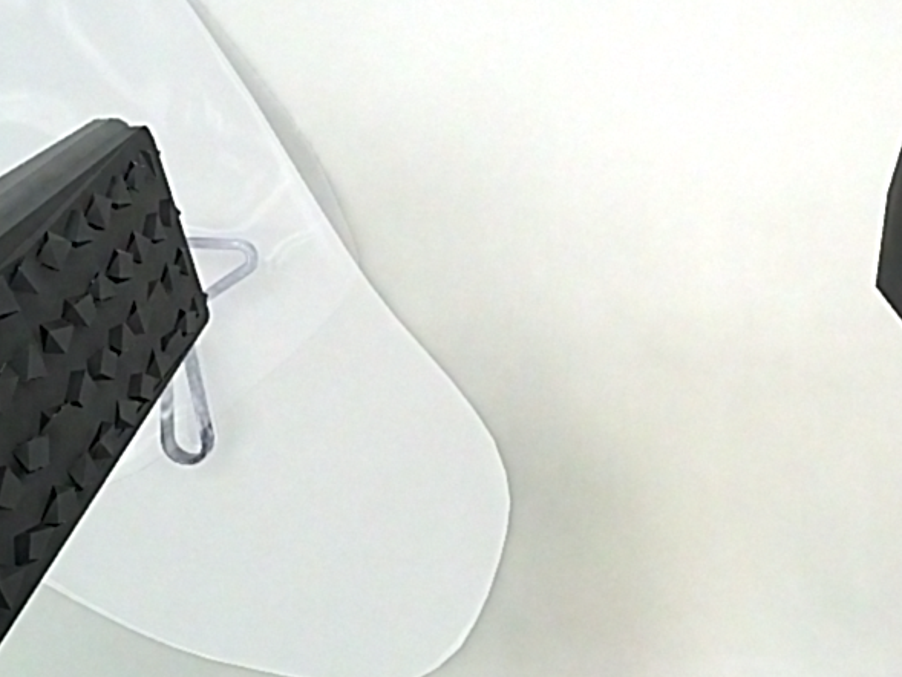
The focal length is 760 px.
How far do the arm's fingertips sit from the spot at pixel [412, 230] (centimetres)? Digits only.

11.7

